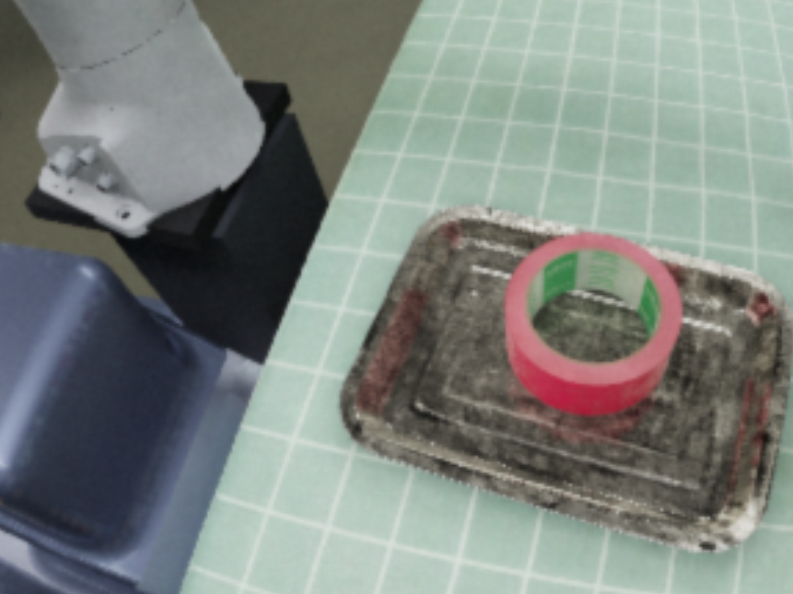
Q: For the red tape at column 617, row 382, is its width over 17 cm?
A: No.
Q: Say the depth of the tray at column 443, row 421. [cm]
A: 39.6 cm.
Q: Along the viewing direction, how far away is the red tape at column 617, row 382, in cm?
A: 34.6 cm.
